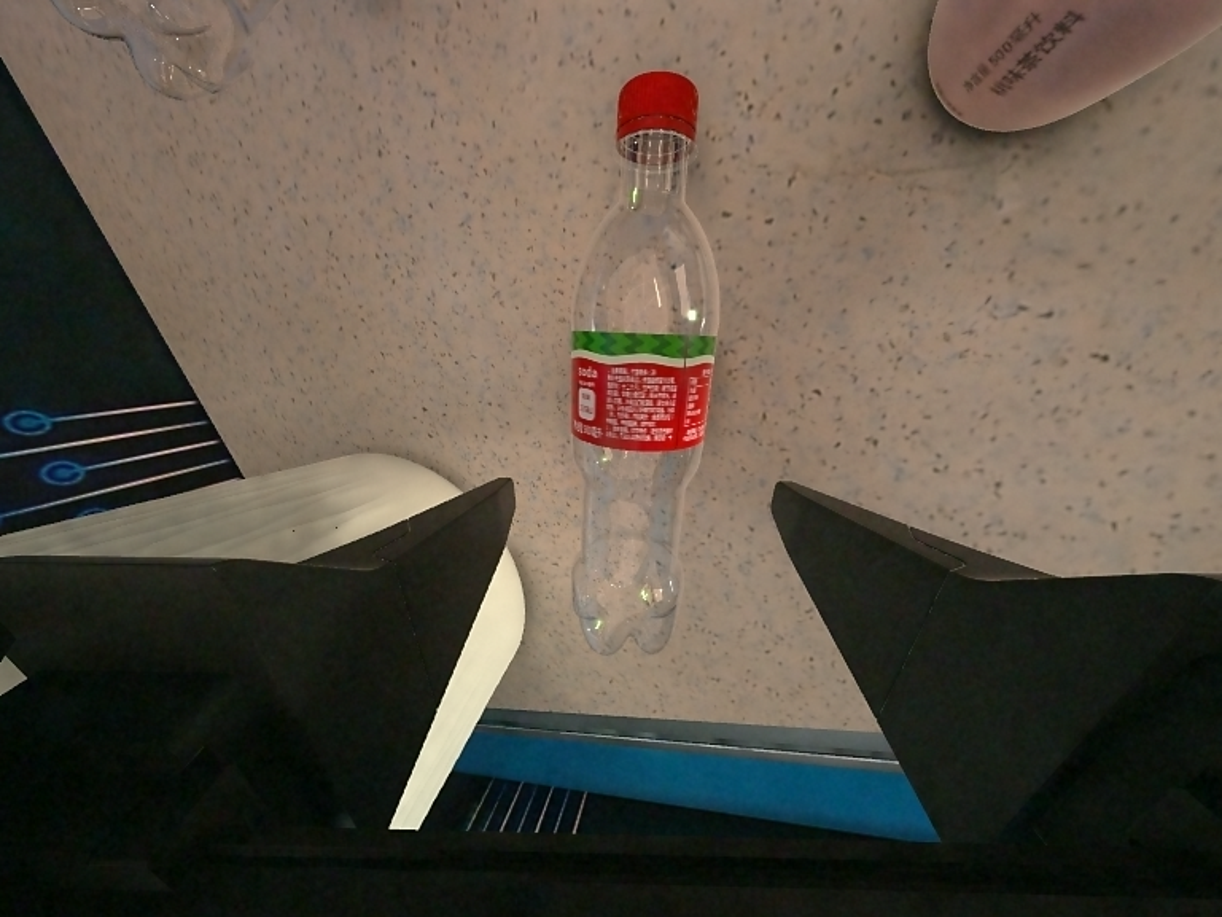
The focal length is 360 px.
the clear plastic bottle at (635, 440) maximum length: 21.8cm
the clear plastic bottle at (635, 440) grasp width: 5.8cm
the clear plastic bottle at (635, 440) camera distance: 13.9cm
